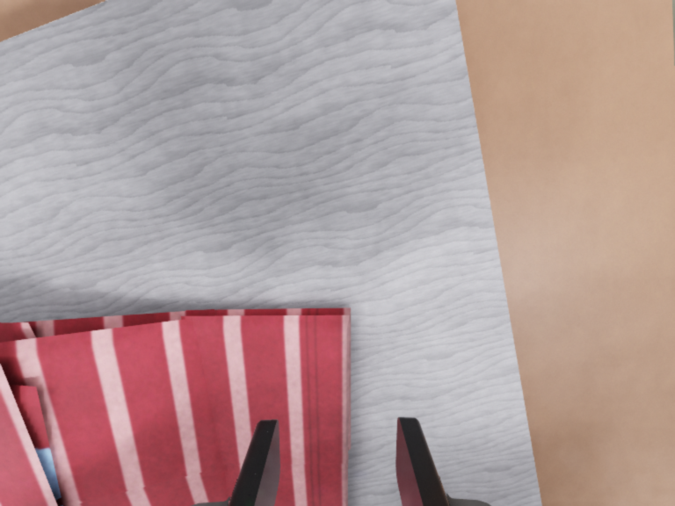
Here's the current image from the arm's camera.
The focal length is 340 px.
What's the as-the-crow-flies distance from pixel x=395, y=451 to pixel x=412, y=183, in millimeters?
142 mm

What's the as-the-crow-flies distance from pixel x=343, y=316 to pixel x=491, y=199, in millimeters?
129 mm

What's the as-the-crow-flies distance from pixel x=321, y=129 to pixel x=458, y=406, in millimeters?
148 mm

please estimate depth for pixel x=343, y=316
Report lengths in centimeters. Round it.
15 cm

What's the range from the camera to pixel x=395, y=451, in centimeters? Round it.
18 cm

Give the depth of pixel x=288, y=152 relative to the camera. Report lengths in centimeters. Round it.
14 cm

